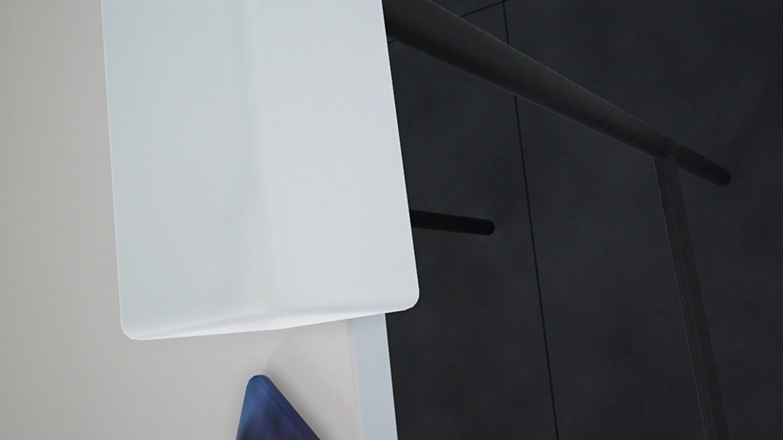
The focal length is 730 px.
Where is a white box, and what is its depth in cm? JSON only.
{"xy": [301, 156], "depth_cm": 14.6}
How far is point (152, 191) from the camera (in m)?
0.15
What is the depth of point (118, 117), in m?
0.16
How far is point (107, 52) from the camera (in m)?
0.17
